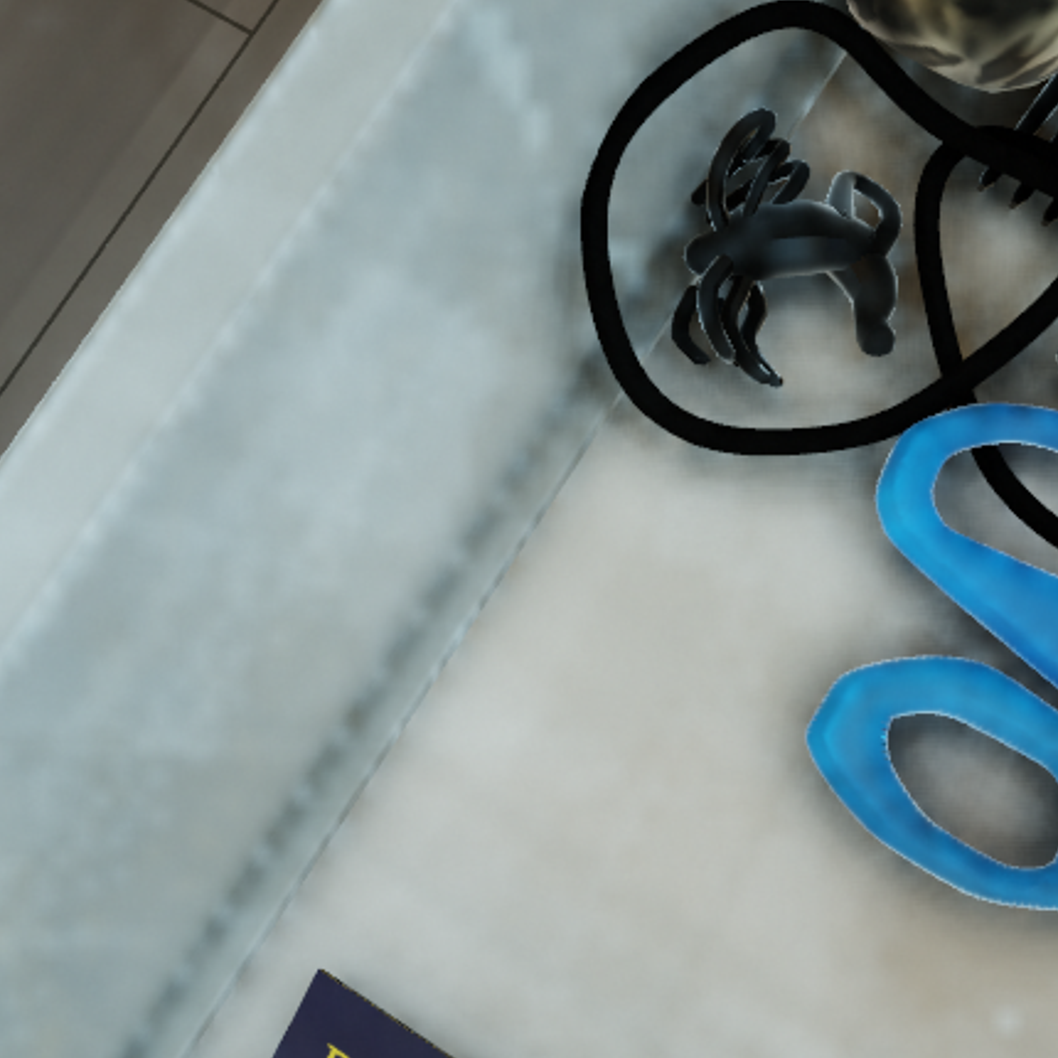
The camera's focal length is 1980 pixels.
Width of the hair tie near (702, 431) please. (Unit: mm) 59 millimeters
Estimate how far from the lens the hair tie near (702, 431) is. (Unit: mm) 261 millimeters
